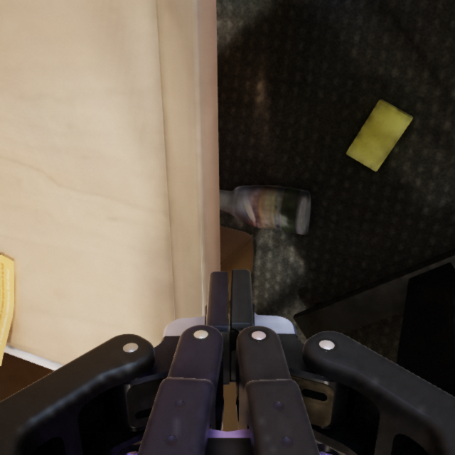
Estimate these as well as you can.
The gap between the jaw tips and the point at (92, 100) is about 12.8 cm.
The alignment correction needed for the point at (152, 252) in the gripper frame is 4.2 cm left and 1.8 cm down.
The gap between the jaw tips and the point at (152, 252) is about 8.8 cm.
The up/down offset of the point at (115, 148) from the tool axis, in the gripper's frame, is 3.8 cm up.
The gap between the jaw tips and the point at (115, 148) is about 10.9 cm.
